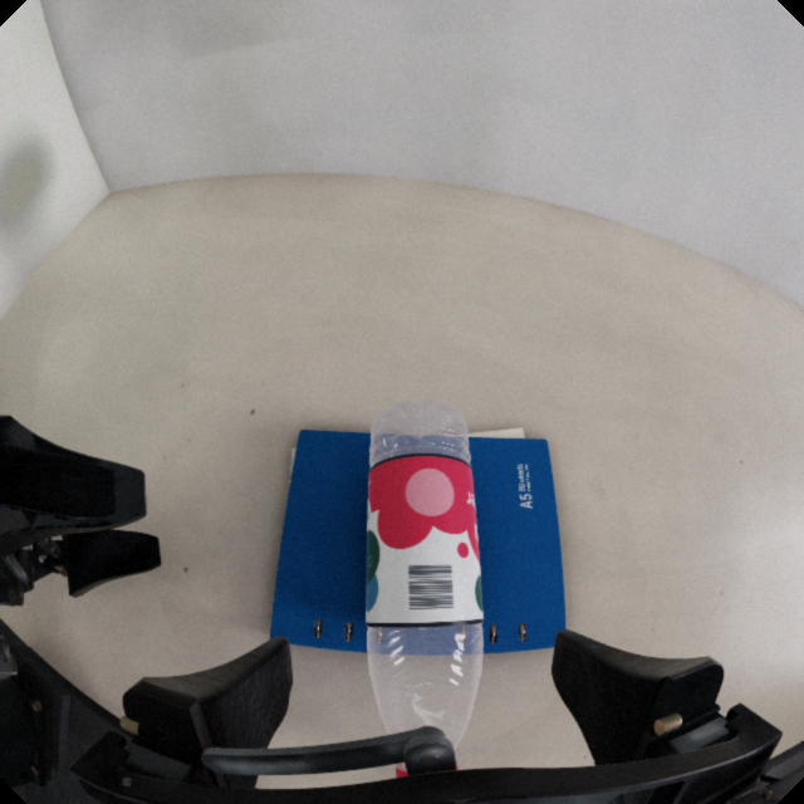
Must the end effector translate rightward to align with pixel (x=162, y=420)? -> no
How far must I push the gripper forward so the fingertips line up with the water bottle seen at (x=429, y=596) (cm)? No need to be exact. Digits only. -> 4
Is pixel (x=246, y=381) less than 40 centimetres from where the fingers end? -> yes
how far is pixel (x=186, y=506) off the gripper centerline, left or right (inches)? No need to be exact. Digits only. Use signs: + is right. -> -7
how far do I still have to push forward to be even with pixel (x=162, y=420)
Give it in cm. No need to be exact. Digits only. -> 16
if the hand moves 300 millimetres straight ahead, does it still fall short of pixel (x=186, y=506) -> no
